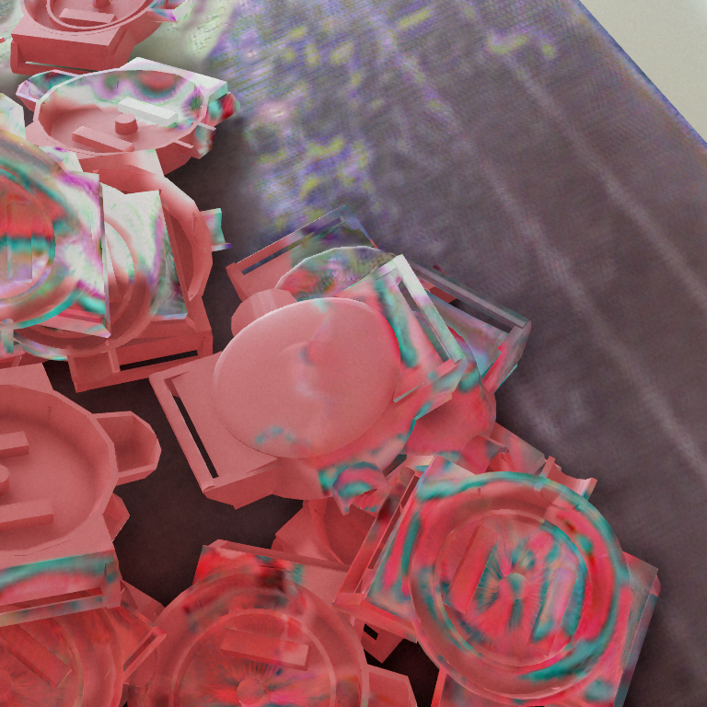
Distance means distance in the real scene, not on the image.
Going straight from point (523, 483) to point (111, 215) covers 4.6in.
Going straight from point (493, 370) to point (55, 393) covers 3.6in.
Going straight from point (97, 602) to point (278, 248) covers 4.8in.
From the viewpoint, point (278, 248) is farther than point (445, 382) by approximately 2.4in.
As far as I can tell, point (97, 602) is 10.7in from the camera.
